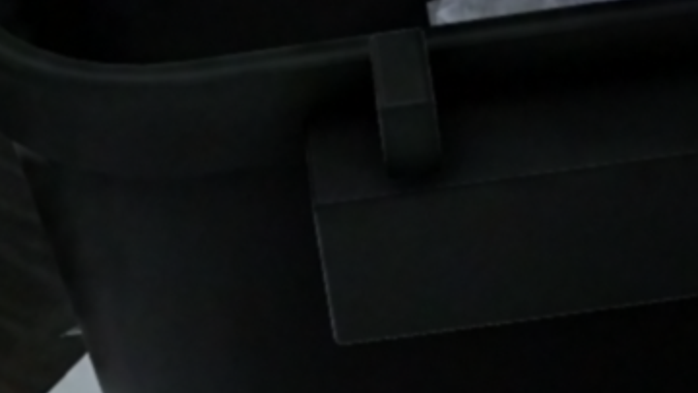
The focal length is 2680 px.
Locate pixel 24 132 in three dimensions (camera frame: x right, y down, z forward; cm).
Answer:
(-4.3, -0.9, 35.7)

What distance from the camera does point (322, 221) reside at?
33.6 centimetres

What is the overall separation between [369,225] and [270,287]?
0.139 feet

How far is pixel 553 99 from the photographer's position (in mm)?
343

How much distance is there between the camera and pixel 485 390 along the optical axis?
1.301 feet

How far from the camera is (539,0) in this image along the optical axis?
0.47m

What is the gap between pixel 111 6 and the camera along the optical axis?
18.57 inches

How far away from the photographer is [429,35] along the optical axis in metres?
0.34

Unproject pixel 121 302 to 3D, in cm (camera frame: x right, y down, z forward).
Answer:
(-3.3, 1.5, 38.5)

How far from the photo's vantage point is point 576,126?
33.9 centimetres

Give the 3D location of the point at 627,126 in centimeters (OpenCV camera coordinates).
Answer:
(3.5, -0.9, 33.8)

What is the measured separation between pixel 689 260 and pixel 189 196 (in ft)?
0.22

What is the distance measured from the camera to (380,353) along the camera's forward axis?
0.39 meters

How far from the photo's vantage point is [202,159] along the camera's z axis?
351mm

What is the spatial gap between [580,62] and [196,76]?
4.9cm

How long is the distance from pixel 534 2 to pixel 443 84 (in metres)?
0.13
